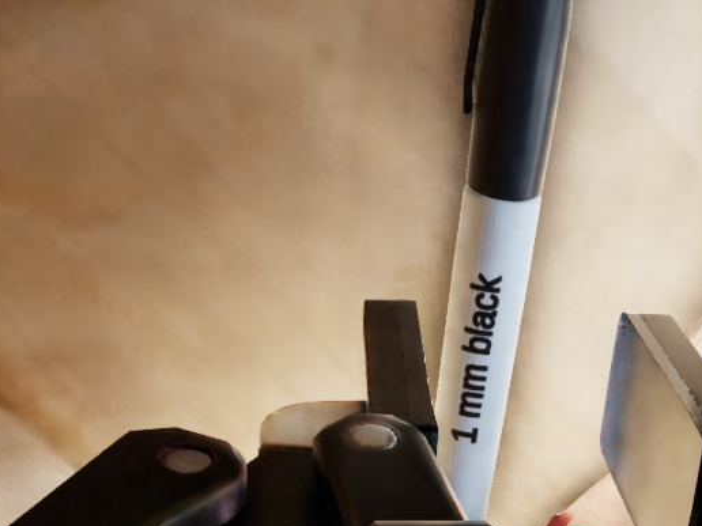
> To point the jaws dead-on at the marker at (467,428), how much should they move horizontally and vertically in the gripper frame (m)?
It's 0.001 meters to the left and 0.024 meters down in the gripper's frame.
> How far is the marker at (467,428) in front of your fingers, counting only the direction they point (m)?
Around 0.027 meters to go.
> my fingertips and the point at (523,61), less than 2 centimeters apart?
No.
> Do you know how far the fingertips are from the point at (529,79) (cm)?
About 4.4 centimeters from the point at (529,79).
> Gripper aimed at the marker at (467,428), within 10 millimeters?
No.
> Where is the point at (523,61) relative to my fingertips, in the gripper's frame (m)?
The TCP reaches the point at (523,61) after a tool-frame translation of 0.004 meters to the right, 0.037 meters up and 0.027 meters forward.
